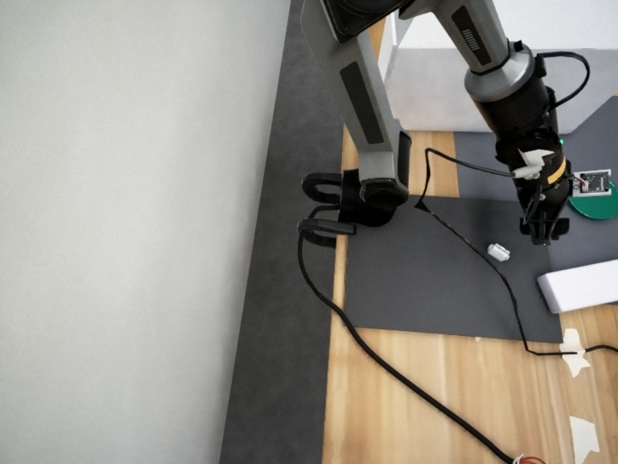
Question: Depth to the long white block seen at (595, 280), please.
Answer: 532 mm.

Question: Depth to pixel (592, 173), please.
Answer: 460 mm.

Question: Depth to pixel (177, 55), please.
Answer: 606 mm.

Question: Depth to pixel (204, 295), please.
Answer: 849 mm.

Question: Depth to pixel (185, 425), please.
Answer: 787 mm.

